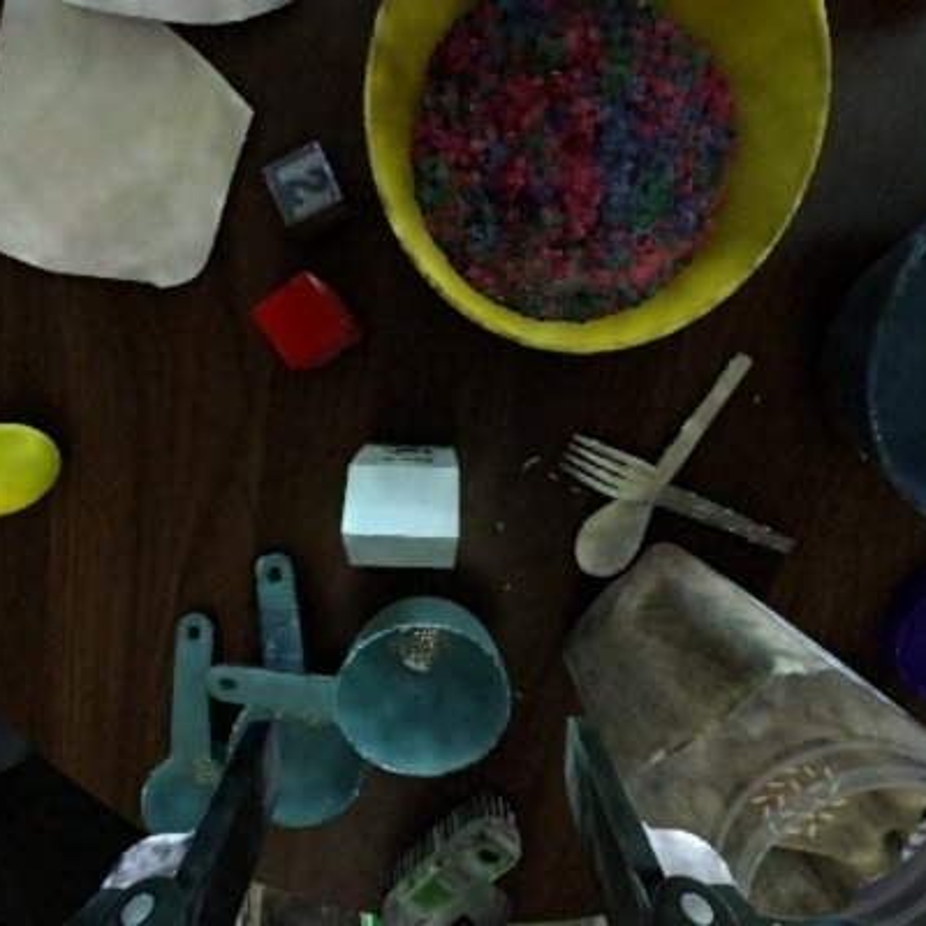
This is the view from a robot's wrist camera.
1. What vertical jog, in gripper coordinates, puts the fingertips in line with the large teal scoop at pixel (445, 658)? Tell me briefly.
The gripper should go 93 millimeters down.
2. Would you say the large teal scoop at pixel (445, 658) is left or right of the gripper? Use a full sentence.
To reach the large teal scoop at pixel (445, 658), the hand has to go right.
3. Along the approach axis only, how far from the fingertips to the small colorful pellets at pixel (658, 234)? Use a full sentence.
Depth-wise, along the approach, the small colorful pellets at pixel (658, 234) lie in front of the fingers by 126 millimeters.
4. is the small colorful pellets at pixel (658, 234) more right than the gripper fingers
yep
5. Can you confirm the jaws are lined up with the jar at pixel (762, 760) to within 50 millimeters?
nope
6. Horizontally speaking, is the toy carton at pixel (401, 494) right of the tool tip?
nope
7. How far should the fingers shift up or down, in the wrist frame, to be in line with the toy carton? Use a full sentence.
In the gripper's frame, the toy carton sits relative to its pointing line, up or down, at 34 millimeters up.
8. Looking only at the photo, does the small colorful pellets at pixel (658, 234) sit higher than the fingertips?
Yep.
